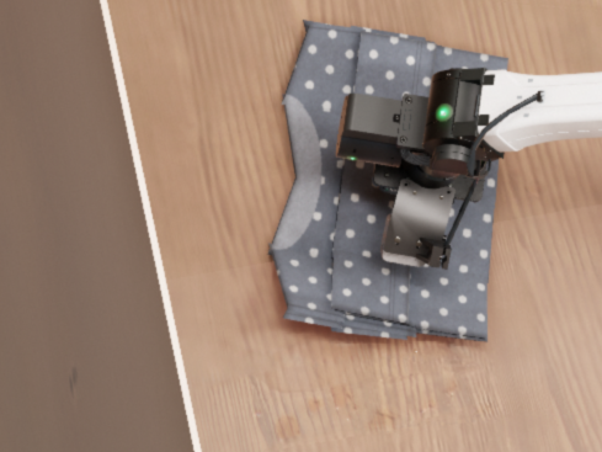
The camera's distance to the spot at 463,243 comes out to 14.8 feet.
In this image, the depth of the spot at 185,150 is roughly 14.8 feet.
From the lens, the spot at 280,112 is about 14.9 feet away.
